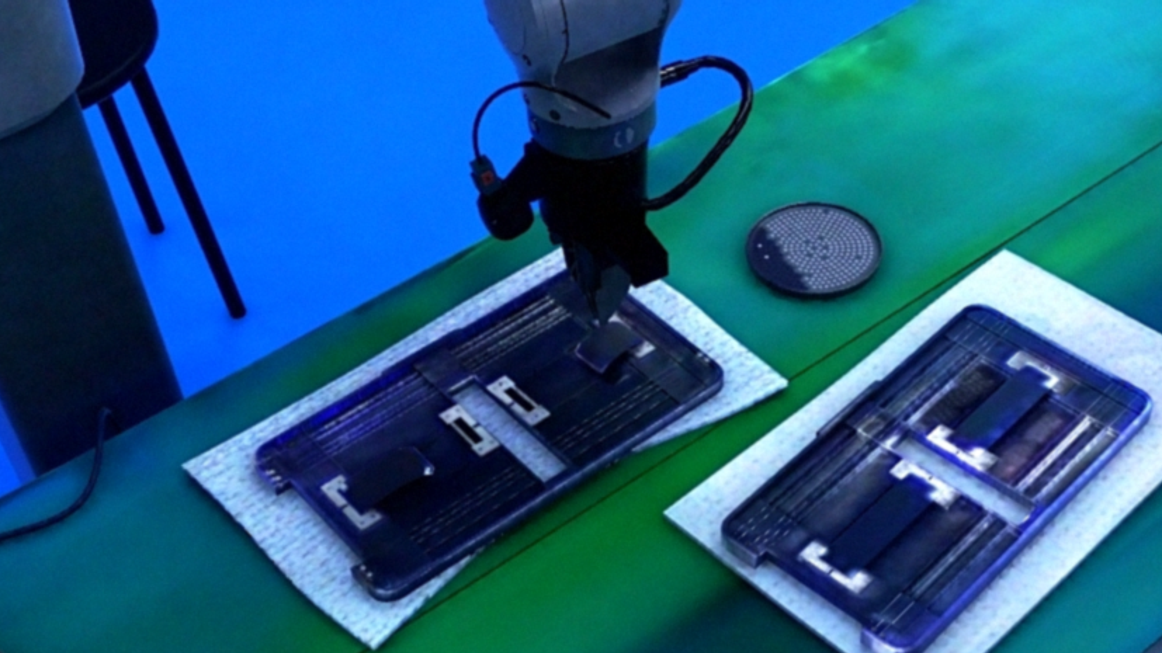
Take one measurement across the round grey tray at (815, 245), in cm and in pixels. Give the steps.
Physical size: about 10.2 cm
Edge pixels: (744, 250), (883, 250)
Apparent size = 883 - 744 = 139 px
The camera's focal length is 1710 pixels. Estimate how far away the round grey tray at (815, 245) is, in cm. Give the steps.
Depth = focal length * physical size / apparent size = 1710 * 10.2 / 139 = 125.5 cm
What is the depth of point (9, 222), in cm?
108.1
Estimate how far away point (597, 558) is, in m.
1.077
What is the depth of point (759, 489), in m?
1.090
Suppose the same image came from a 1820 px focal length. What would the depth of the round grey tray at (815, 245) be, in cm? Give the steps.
Depth = focal length * physical size / apparent size = 1820 * 10.2 / 139 = 133.6 cm
